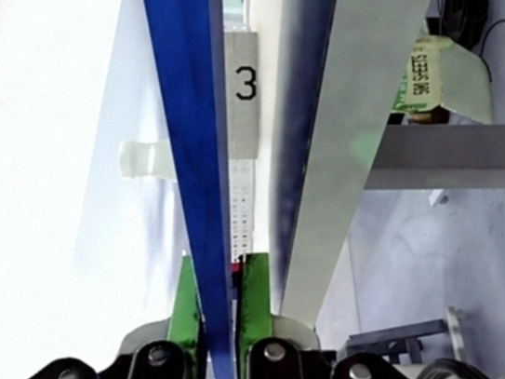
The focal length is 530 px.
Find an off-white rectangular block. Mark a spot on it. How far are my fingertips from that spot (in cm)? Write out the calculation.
Where the fingertips would meet: pixel (222, 283), depth ≈ 16.4 cm
Off-white rectangular block: pixel (246, 53), depth ≈ 46.9 cm
Ahead = object depth − fingertip depth = 46.9 − 16.4 = 30.5 cm
Right of the fingertips ≈ 0.7 cm
Down from the fingertips ≈ -12.6 cm
Distance = √(ahead² + right² + down²) = √(30.5² + 0.7² + (-12.6)²) = 33.0 cm
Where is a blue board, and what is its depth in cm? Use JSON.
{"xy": [179, 29], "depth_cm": 5.1}
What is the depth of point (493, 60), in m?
1.916
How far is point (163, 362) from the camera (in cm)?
11.7
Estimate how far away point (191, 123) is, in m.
0.063
